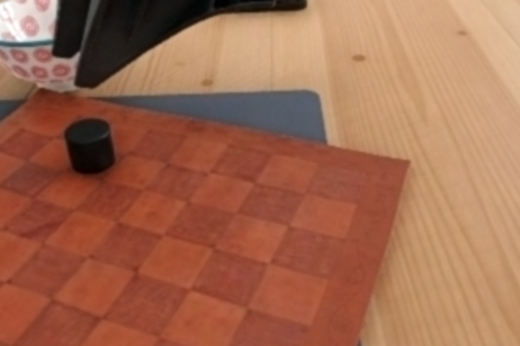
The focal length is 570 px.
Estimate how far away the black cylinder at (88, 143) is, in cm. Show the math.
Actual span ≈ 3.5 cm
Edge pixels: (84, 119), (95, 173)
Span in pixels = √((95 - 84)² + (173 - 119)²) = 55 px
Depth = focal length · actual span / span in pixels = 570 · 3.5 / 55 = 36.3 cm
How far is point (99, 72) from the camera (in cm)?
31.9
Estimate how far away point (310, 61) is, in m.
0.465
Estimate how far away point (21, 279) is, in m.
0.287
